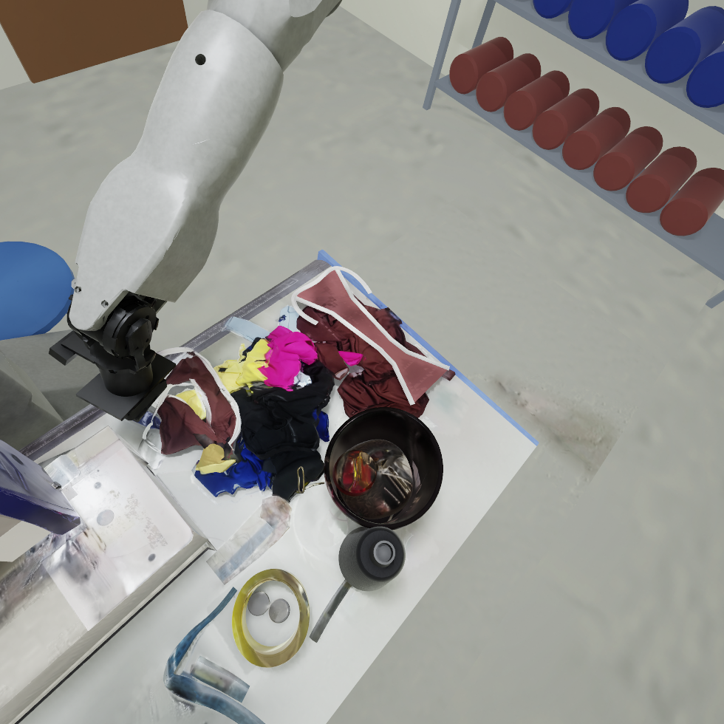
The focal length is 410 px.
Which is farther away in this picture, the point at (151, 143) or the point at (284, 455)? The point at (284, 455)
From this vantage point, how far off is the black thread cone at (358, 559)? About 47.6 centimetres
What depth does the camera see the yellow fabric scraps at (250, 369) at? About 63.5 centimetres
So how far is the blue bent strip at (205, 698) from the black thread cone at (358, 559)? About 24.9 centimetres
How far from the camera would you say the whitish strip at (263, 522) is? About 58.5 centimetres
